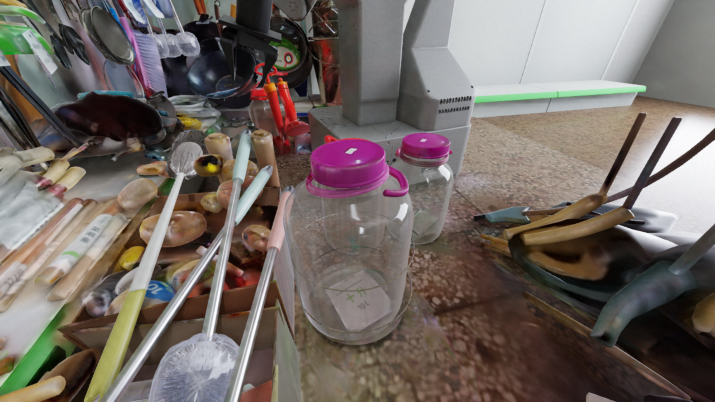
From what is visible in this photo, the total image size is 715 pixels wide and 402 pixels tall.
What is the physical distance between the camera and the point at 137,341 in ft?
1.21

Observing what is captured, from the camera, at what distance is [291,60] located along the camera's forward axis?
1446 mm

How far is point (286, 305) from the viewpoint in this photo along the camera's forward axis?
481 millimetres

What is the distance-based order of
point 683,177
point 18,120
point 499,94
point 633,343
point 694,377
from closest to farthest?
point 694,377
point 633,343
point 18,120
point 683,177
point 499,94

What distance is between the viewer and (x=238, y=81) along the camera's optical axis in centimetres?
134.2

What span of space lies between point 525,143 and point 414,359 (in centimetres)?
138.2

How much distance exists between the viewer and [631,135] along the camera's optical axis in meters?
0.45

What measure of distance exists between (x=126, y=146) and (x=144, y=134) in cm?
5.5

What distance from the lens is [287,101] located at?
1.35 meters

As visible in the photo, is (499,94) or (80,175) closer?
(80,175)

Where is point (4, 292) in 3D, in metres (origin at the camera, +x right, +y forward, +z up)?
(-0.514, 0.377, -0.134)

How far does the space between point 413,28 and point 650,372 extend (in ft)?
3.33

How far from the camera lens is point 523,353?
48.9 centimetres

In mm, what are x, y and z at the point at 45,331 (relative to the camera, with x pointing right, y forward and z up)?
(-421, 349, -177)

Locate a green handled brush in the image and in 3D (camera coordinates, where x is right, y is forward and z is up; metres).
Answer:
[206, 364], at (-0.160, 0.274, -0.173)

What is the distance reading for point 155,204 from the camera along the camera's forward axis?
605 millimetres

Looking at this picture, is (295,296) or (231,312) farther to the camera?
(295,296)

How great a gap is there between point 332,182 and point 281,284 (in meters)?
0.23
